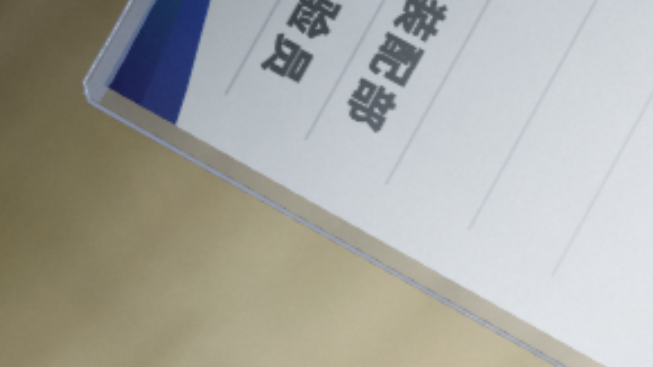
Camera-to-point x=190, y=39 range in cm? Format: JSON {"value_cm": 21.8}
Report the depth value at point x=179, y=172. Answer in cm. Format: JSON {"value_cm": 21.8}
If I'm looking through this camera, how far away is point x=244, y=82 in cm? Format: JSON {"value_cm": 21.6}
Are the camera and point x=570, y=341 separated by more than 40 cm? Format: JSON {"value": false}
